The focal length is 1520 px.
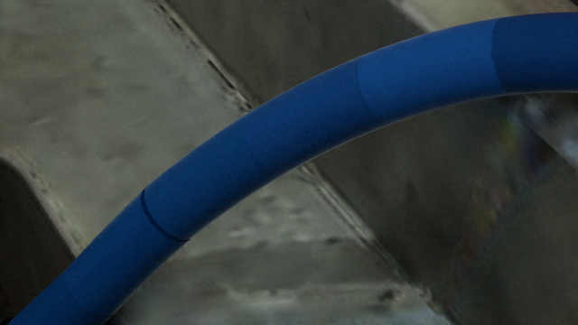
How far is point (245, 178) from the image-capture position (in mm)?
386

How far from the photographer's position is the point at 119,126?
497 mm

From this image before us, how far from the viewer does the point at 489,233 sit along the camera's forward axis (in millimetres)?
398

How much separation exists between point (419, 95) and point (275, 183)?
12.1 centimetres

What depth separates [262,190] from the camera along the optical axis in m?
0.472

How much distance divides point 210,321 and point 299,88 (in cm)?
8.4

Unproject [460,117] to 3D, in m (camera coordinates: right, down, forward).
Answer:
(0.045, -0.012, 0.398)

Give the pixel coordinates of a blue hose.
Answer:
[542, 39]

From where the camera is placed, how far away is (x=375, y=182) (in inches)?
17.55

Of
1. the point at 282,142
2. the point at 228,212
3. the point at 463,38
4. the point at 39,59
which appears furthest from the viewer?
the point at 39,59

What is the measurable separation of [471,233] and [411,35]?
0.056 m

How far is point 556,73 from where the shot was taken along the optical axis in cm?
34.1

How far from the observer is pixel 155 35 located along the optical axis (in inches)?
21.14

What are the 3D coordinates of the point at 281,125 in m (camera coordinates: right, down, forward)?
(-0.002, -0.009, 0.377)

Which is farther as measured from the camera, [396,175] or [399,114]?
[396,175]

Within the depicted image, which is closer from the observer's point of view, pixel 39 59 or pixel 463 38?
pixel 463 38

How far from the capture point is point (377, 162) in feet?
1.450

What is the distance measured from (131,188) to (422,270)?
0.322 ft
